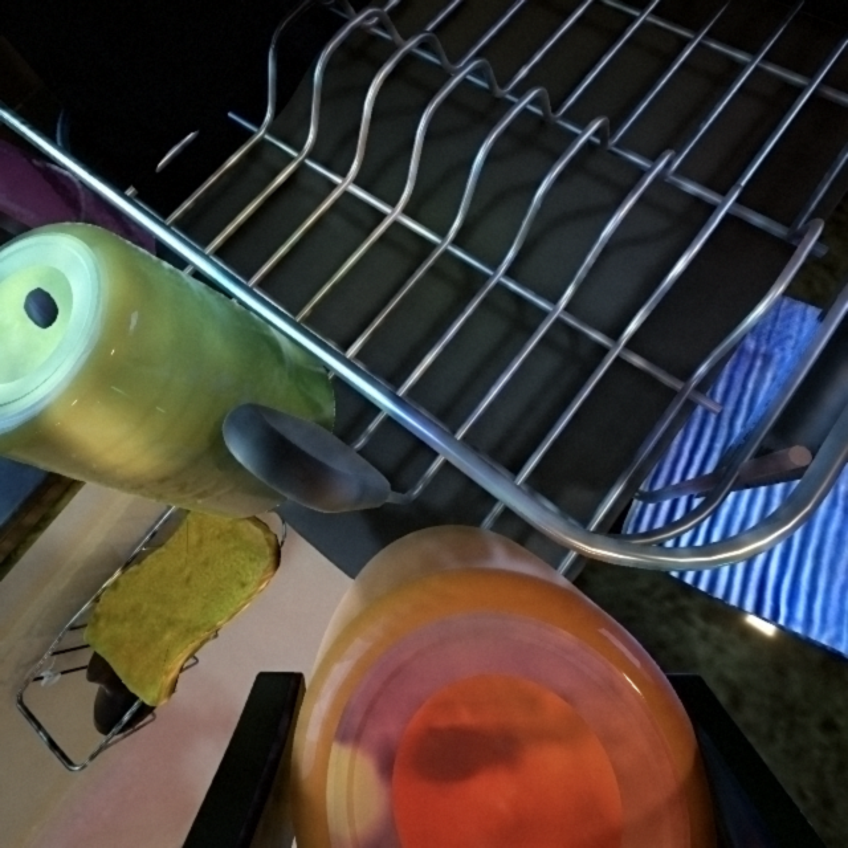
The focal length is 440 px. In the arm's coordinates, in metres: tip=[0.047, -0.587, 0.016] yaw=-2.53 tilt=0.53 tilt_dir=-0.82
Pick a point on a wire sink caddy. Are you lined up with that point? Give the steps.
Wire sink caddy: pixel (21, 709)
Spot straight below the gripper: (467, 610)
Offset right in the picture ≈ -0.287 m
Offset up in the picture ≈ -0.075 m
Picture right, in the arm's axes = (cos(yaw), sin(yaw)) = (cos(-2.53), sin(-2.53)) = (-0.819, -0.574)
Picture up, in the arm's axes = (-sin(yaw), cos(yaw)) = (0.574, -0.819)
Move = offset right × picture right + offset up × picture up = -0.287 × (-0.819, -0.574) + (-0.075) × (0.574, -0.819) = (0.192, 0.226) m
New position = tip + move = (0.047, -0.587) + (0.192, 0.226) = (0.239, -0.361) m
Length of the move = √(0.192² + 0.226²) = 0.297 m
Lined up (within 0.02 m)? 0.297 ≥ 0.02, so no
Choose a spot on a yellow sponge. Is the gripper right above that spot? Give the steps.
Yellow sponge: pixel (239, 559)
Spot straight below the gripper: (467, 610)
Offset right in the picture ≈ -0.140 m
Offset up in the picture ≈ 0.019 m
Picture right, in the arm's axes = (cos(yaw), sin(yaw)) = (cos(-2.53), sin(-2.53)) = (-0.819, -0.574)
Picture up, in the arm's axes = (-sin(yaw), cos(yaw)) = (0.574, -0.819)
Move = offset right × picture right + offset up × picture up = -0.140 × (-0.819, -0.574) + 0.019 × (0.574, -0.819) = (0.126, 0.065) m
New position = tip + move = (0.047, -0.587) + (0.126, 0.065) = (0.173, -0.522) m
Length of the move = √(0.126² + 0.065²) = 0.142 m
Lined up (within 0.02 m)? 0.142 ≥ 0.02, so no
